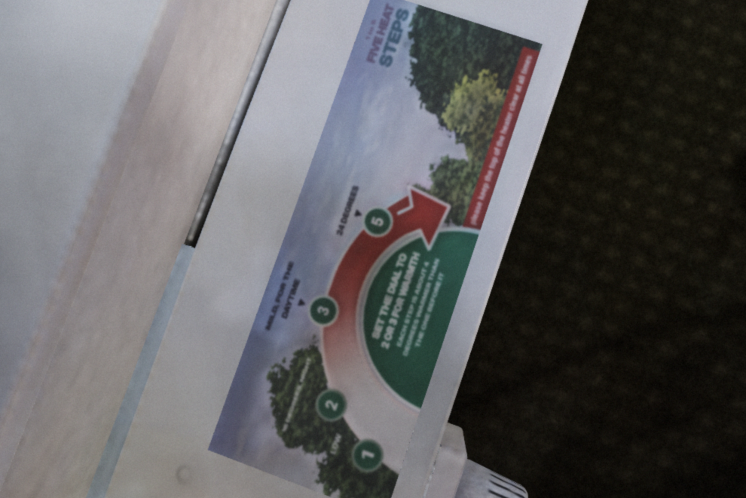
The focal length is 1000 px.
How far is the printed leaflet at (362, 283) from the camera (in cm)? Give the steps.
Real size ≈ 20.3 cm
Edge pixels: (296, 483), (452, 15)
Apparent size = sqrt((452 - 296)^2 + (483 - 15)^2) = 493 px
Distance = focal length * real size / apparent size = 1000 * 20.3 / 493 = 41.2 cm
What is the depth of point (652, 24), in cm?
104.5
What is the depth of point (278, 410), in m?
0.407
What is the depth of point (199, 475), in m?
0.405
